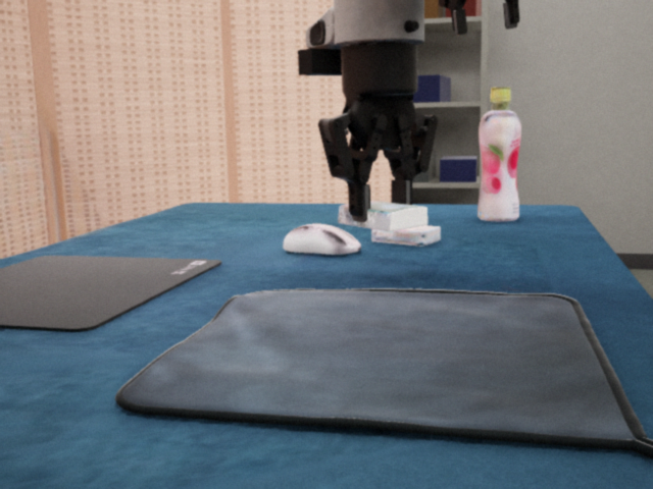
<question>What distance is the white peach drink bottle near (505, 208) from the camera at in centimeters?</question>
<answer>about 113.7 cm</answer>
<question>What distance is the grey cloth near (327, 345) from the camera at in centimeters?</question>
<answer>about 52.0 cm</answer>
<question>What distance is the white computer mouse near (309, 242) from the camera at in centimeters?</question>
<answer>about 89.8 cm</answer>
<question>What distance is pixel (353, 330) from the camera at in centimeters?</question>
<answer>about 55.6 cm</answer>
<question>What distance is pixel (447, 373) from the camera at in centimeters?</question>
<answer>about 45.6 cm</answer>
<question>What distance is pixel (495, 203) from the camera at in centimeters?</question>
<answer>about 113.9 cm</answer>
